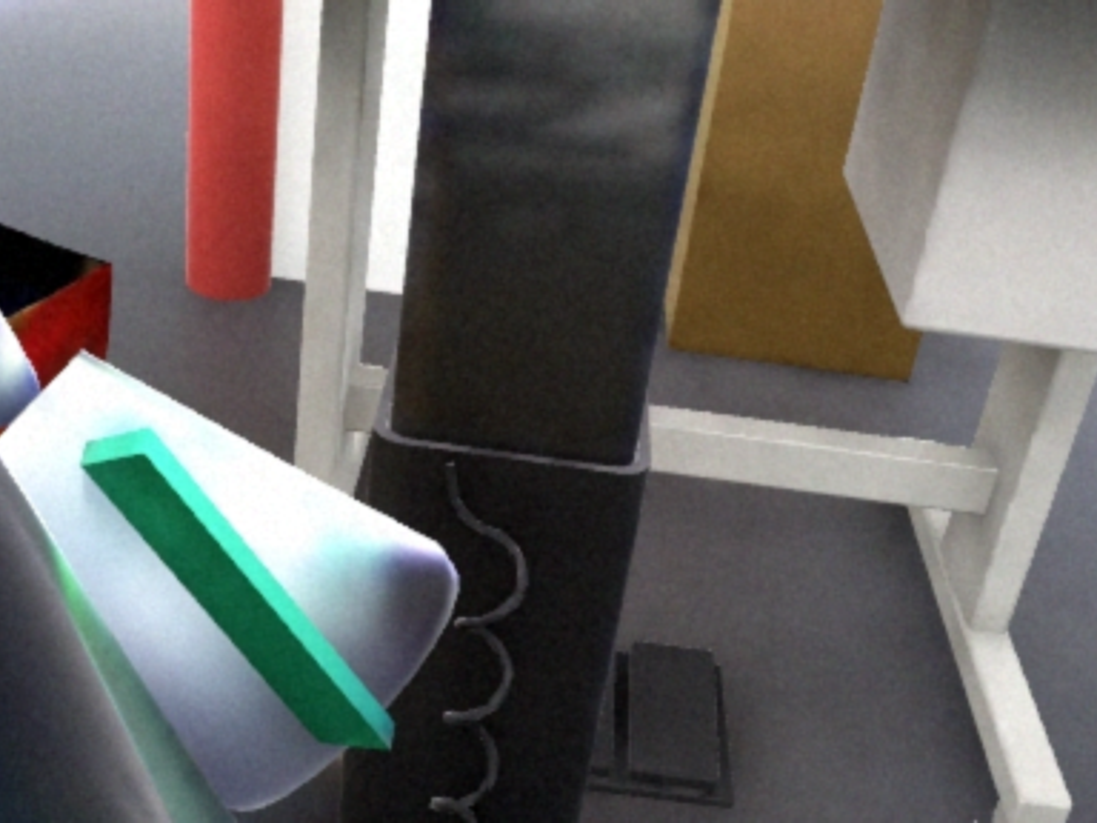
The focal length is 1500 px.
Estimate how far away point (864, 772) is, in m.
1.754
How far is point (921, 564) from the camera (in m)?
2.158
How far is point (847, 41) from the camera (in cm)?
238.3
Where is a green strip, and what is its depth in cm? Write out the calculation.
Position in the image: (232, 575)
Edges: (107, 437), (375, 748)
Apparent size = √((375 - 107)² + (748 - 437)²) = 411 px
Physical size ≈ 7.7 cm
Distance from the camera = focal length × physical size / apparent size = 1500 × 7.7 / 411 = 28.1 cm
